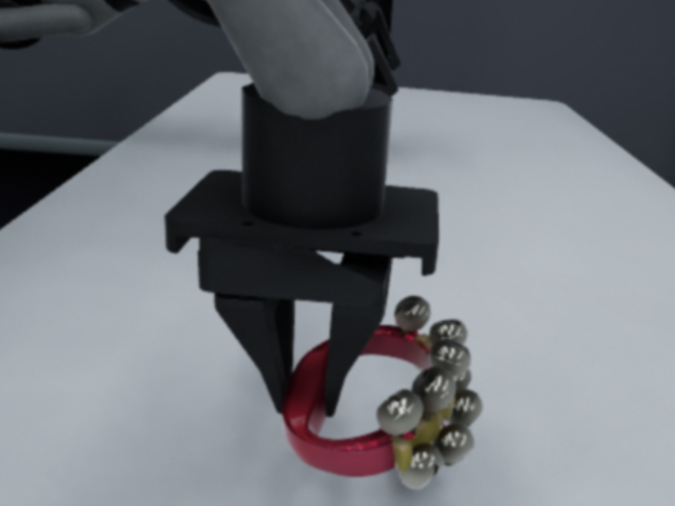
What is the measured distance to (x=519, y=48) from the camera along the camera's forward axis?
1.876 metres

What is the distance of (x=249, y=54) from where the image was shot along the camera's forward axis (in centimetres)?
22.8

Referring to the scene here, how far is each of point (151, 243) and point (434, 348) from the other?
373mm

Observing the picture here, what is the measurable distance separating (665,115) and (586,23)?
0.377 metres

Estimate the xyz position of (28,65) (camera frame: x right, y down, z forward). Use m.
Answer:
(-0.835, -0.516, 1.984)

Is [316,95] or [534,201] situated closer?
[316,95]

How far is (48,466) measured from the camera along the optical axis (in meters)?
0.356

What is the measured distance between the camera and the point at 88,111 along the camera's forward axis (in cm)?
202.5

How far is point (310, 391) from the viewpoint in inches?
12.36

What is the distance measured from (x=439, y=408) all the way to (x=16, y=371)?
274mm

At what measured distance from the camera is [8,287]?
52.6 cm

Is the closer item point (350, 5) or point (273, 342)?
point (273, 342)

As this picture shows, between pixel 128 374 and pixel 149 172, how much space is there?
1.327ft

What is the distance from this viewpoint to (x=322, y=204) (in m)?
0.251

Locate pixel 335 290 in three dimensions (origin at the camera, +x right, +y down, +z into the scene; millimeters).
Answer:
(0, 14, 260)

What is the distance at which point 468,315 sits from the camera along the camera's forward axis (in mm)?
511

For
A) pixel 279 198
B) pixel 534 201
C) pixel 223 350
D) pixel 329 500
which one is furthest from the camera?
pixel 534 201

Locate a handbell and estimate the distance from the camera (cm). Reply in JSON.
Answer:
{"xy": [447, 399], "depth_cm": 27.6}
